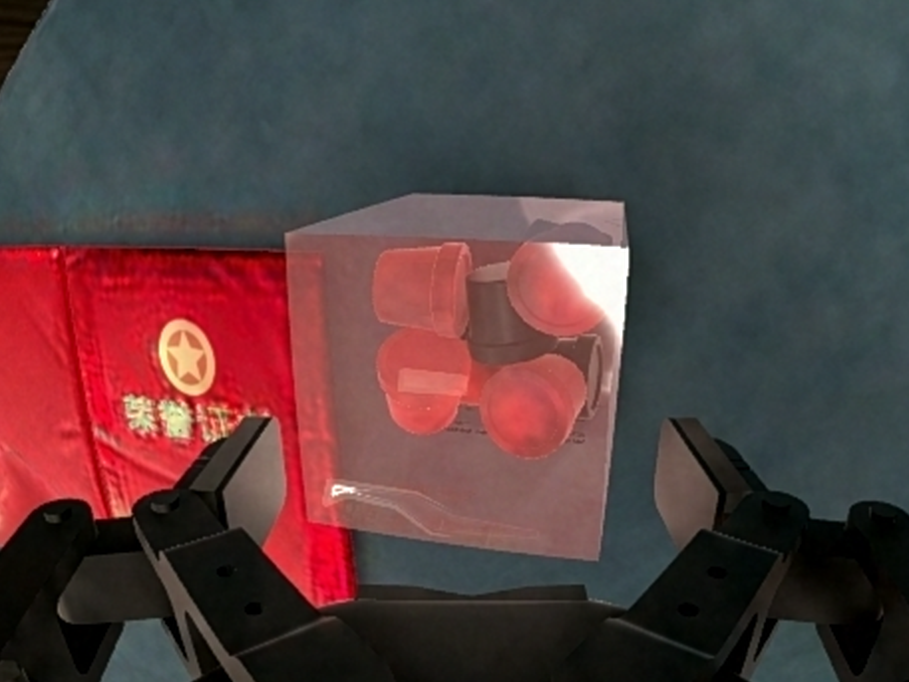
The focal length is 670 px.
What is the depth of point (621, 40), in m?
0.227
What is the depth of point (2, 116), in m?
0.294
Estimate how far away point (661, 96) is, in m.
0.230
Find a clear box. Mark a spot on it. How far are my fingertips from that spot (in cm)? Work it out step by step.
Where the fingertips would meet: pixel (470, 447), depth: about 15.2 cm
Clear box: pixel (446, 301), depth: about 15.6 cm
Forward = object depth - fingertip depth = 15.6 - 15.2 = 0.4 cm
Right of the fingertips: about -0.6 cm
Down from the fingertips: about -3.4 cm
Total distance = sqrt(forward^2 + right^2 + down^2) = sqrt(0.4^2 + (-0.6)^2 + (-3.4)^2) = 3.5 cm
